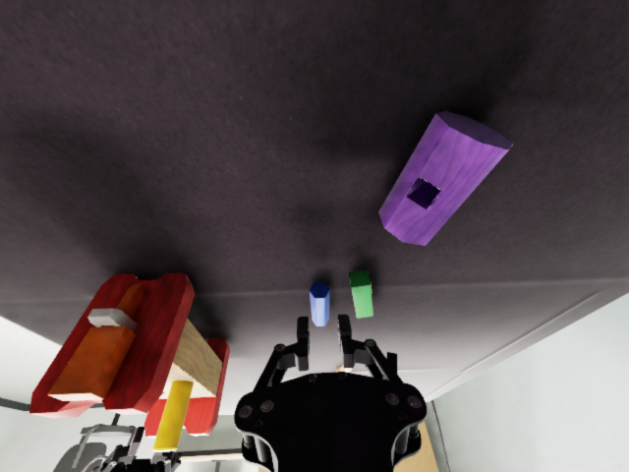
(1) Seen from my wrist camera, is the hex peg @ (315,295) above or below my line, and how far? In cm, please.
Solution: 1.7 cm up.
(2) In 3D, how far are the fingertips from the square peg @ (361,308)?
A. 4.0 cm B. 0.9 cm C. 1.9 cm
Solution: A
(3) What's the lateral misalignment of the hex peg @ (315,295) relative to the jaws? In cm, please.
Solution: 0.5 cm to the left.
